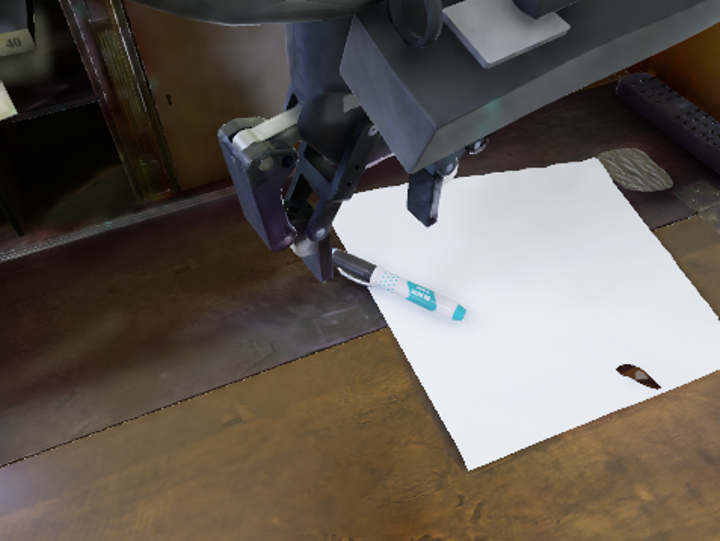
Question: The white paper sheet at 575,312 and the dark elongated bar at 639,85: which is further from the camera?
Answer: the dark elongated bar

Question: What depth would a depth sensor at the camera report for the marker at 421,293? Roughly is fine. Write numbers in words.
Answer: fifty-two centimetres

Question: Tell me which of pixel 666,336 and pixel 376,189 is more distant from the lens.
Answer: pixel 376,189

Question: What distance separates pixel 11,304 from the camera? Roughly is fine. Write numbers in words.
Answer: fifty-four centimetres

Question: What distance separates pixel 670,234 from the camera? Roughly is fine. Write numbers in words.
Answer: fifty-nine centimetres

